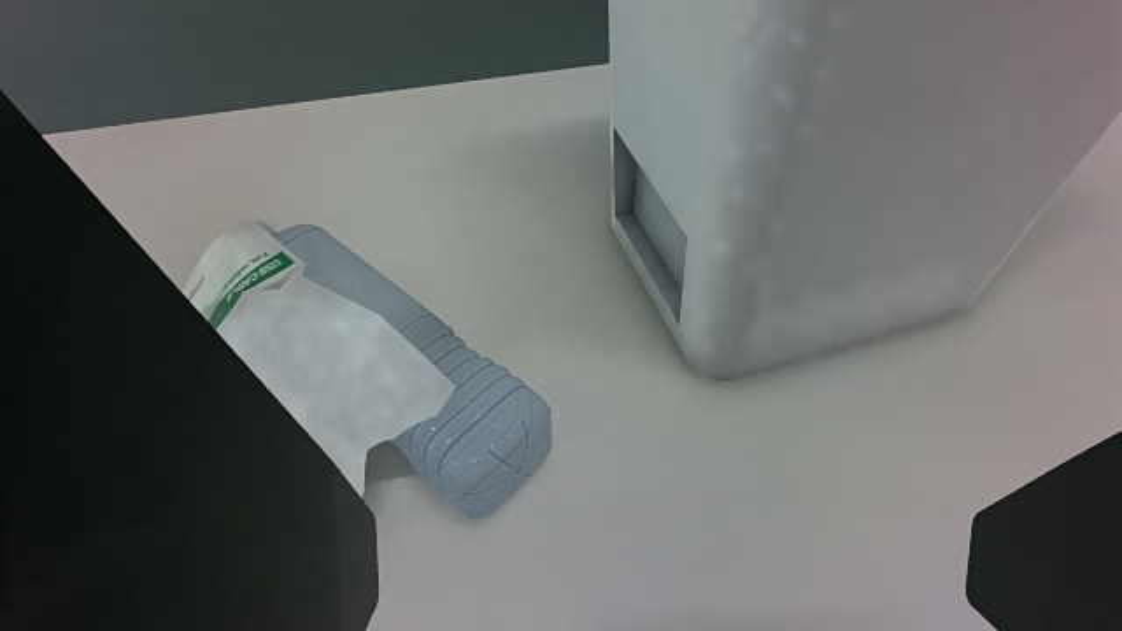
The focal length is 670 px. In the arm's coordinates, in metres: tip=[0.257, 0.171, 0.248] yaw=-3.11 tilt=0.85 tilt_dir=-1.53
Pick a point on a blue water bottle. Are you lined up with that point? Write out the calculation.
Blue water bottle: at (481, 412)
Spot straight below the gripper: below the image
Gap right in the image ≈ -0.054 m
Gap up in the image ≈ 0.137 m
Image right, in the arm's axes = (cos(yaw), sin(yaw)) = (cos(-3.11), sin(-3.11)) = (-1.000, -0.032)
Image up, in the arm's axes = (-sin(yaw), cos(yaw)) = (0.032, -1.000)
Move = gap right * image right + gap up * image up = -0.054 * (-1.000, -0.032) + 0.137 * (0.032, -1.000) = (0.058, -0.135) m
Goal = tip + move = (0.257, 0.171) + (0.058, -0.135) = (0.315, 0.036) m
Distance to move = sqrt(0.058^2 + (-0.135)^2) = 0.147 m
Lined up (within 0.02 m)? 0.147 >= 0.02, so no
